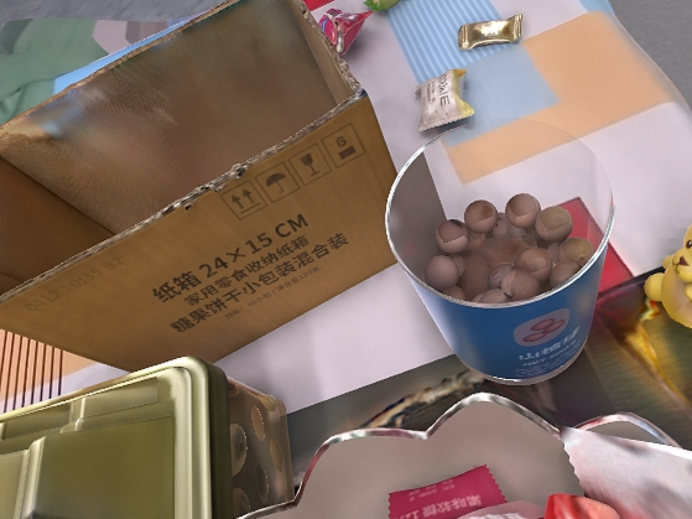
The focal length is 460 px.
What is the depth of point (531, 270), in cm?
24.7
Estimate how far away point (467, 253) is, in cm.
28.2
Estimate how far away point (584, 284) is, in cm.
19.7
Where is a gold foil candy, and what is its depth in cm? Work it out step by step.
Location: (505, 30)
Opposite edges: (457, 39), (522, 27)
Size in the image = sqrt((522 - 457)^2 + (39 - 27)^2) = 66 px
True size: about 6.2 cm
Depth = focal length * true size / size in the image = 460 * 6.2 / 66 = 43.2 cm
